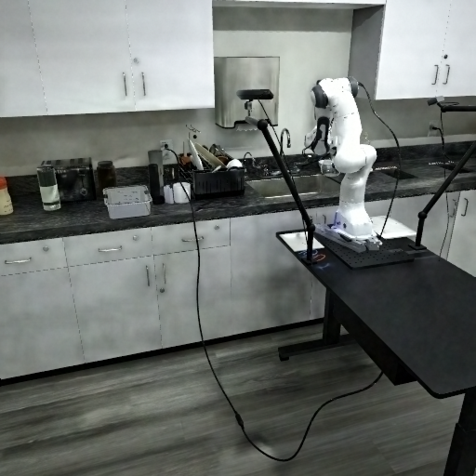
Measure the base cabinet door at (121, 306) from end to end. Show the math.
Real size ≈ 40.2 cm
Edge pixels: (76, 315), (157, 300)
Apparent size = √((157 - 76)² + (315 - 300)²) = 82 px
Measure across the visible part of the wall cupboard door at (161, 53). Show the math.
Real size ≈ 39.9 cm
Edge pixels: (130, 55), (212, 52)
Apparent size = √((212 - 130)² + (55 - 52)²) = 82 px
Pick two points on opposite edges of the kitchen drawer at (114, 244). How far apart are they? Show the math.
Real size ≈ 39.5 cm
Edge pixels: (65, 251), (151, 239)
Apparent size = √((151 - 65)² + (251 - 239)²) = 87 px
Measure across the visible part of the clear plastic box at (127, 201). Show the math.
Real size ≈ 21.7 cm
Edge pixels: (105, 204), (152, 199)
Apparent size = √((152 - 105)² + (204 - 199)²) = 47 px
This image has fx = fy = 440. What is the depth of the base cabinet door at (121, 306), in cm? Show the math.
Depth = focal length · real size / apparent size = 440 · 40.2 / 82 = 215.7 cm
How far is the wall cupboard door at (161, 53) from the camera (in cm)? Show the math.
Depth = focal length · real size / apparent size = 440 · 39.9 / 82 = 214.1 cm
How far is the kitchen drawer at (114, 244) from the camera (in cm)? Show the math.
Depth = focal length · real size / apparent size = 440 · 39.5 / 87 = 199.8 cm
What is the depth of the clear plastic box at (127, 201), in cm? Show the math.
Depth = focal length · real size / apparent size = 440 · 21.7 / 47 = 203.1 cm
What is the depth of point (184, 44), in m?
2.095
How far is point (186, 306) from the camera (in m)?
2.315
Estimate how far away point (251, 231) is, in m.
2.265
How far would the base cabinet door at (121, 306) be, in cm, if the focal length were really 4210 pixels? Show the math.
Depth = focal length · real size / apparent size = 4210 · 40.2 / 82 = 2063.9 cm
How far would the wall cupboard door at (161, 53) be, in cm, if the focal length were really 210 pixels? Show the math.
Depth = focal length · real size / apparent size = 210 · 39.9 / 82 = 102.2 cm
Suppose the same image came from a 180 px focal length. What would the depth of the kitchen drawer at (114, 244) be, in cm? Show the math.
Depth = focal length · real size / apparent size = 180 · 39.5 / 87 = 81.7 cm
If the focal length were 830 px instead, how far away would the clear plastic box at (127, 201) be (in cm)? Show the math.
Depth = focal length · real size / apparent size = 830 · 21.7 / 47 = 383.2 cm
